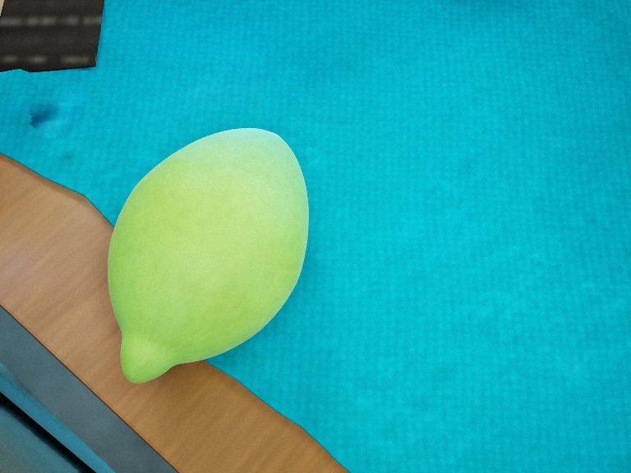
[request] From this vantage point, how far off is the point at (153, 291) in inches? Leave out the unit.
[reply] 6.5
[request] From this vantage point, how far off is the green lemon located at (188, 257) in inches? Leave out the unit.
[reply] 6.4
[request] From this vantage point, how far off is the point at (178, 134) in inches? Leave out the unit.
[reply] 9.1
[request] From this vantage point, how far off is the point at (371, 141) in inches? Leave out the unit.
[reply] 9.2
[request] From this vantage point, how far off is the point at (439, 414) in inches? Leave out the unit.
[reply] 7.8
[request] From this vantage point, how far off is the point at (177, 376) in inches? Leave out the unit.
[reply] 7.9
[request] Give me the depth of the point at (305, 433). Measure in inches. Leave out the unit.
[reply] 7.7
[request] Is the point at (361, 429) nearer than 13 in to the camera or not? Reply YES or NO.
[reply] YES
